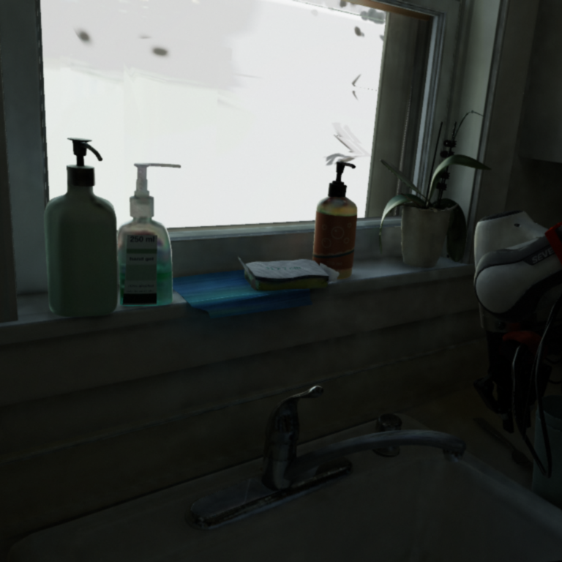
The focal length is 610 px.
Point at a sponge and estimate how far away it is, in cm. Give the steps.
Pixel: (262, 281)
Edges: (244, 273), (337, 277)
Span in pixels = √((337 − 244)² + (277 − 273)²) = 93 px
True span ≈ 13.6 cm
Distance = focal length × true span ÷ span in pixels = 610 × 13.6 ÷ 93 = 89.2 cm
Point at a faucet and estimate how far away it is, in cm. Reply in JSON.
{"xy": [256, 493], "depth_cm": 81.6}
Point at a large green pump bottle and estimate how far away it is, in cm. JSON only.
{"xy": [72, 261], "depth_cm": 67.8}
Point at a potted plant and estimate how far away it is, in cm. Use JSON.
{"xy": [435, 218], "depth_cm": 106.0}
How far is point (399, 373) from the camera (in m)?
1.137
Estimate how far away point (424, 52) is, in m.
1.169
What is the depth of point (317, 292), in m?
0.932
